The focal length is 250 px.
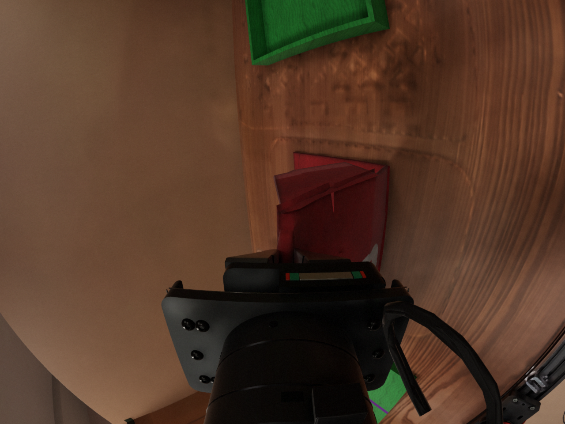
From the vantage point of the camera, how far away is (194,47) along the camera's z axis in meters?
0.475

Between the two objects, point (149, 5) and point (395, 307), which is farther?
point (149, 5)

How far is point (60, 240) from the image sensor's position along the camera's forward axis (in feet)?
1.343

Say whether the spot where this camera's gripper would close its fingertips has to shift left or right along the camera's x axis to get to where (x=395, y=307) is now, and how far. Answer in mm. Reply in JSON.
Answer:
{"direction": "right", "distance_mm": 26}

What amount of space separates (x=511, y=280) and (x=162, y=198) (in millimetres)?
679

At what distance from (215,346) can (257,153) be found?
53.6 cm

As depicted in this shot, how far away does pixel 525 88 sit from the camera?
15.2cm

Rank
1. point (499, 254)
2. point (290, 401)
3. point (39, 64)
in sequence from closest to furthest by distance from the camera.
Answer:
point (290, 401) < point (499, 254) < point (39, 64)

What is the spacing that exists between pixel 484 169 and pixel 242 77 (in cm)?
53.2

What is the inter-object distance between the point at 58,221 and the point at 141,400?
735 millimetres

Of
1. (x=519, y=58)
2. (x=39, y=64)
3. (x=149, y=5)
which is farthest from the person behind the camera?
(x=149, y=5)

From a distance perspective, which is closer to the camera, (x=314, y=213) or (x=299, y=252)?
(x=299, y=252)

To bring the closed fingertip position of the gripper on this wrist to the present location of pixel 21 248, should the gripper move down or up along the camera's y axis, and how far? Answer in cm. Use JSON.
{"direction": "down", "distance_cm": 4.7}

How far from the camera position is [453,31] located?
0.189m

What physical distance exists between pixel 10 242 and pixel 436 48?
836 millimetres

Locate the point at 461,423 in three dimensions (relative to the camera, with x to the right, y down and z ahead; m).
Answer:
(0.371, 0.440, 0.294)

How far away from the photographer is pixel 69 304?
1.469 feet

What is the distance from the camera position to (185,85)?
1.635 ft

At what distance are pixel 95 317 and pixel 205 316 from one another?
67.2 cm

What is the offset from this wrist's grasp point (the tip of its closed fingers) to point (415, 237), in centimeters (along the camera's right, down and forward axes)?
(18.9, 0.1, 13.8)

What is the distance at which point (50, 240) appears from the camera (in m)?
0.393

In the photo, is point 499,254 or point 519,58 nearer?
point 519,58

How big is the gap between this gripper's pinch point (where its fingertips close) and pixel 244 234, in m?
0.569

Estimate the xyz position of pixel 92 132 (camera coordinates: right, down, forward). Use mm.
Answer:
(-395, -166, 402)

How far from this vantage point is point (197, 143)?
568mm

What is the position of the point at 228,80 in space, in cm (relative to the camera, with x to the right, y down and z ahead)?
(-13.3, -32.7, 55.9)

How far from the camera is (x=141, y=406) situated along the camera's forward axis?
2.174 feet
